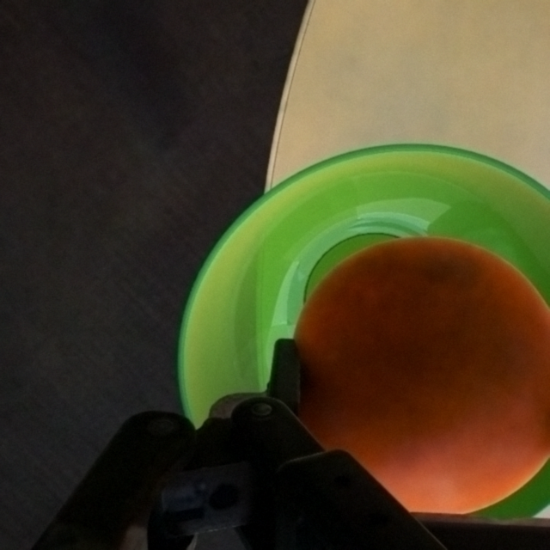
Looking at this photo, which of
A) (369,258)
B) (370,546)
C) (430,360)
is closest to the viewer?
(370,546)

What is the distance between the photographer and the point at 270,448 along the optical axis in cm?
10.7

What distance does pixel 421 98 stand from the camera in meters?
0.26

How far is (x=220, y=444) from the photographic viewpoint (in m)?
0.12

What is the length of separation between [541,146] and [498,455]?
0.18 m

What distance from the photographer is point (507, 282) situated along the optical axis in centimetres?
13.9

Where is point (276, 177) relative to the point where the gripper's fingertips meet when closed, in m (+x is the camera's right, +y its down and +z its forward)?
(-0.039, -0.069, 0.105)

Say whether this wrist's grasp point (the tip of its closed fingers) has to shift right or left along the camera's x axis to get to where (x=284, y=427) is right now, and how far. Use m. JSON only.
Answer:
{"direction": "left", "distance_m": 0.038}

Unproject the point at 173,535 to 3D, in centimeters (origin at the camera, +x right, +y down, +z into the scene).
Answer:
(-1.9, 4.9, 11.5)

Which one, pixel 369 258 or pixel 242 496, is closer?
pixel 242 496

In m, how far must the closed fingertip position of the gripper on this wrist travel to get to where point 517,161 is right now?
0.14

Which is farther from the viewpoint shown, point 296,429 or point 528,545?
point 296,429

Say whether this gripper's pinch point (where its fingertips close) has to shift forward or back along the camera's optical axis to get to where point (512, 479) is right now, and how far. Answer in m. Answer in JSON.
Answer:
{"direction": "back", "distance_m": 0.033}

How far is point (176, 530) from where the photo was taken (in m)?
0.11

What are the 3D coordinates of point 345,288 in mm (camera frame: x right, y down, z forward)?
(17, 3, 146)

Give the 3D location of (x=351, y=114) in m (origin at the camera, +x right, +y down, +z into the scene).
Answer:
(0.033, -0.069, 0.264)

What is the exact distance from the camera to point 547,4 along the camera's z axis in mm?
247

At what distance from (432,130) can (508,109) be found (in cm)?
3.2

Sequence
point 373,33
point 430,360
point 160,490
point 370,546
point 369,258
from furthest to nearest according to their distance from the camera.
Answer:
1. point 373,33
2. point 369,258
3. point 430,360
4. point 160,490
5. point 370,546

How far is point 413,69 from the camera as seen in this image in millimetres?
257

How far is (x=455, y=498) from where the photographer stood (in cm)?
13.5

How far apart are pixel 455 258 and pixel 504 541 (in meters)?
0.07

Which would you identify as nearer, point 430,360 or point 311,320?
point 430,360

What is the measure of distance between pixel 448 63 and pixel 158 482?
21.8 centimetres

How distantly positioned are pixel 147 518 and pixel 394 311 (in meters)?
0.07

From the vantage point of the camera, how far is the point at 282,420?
11.5cm

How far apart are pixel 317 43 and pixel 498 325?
0.17m
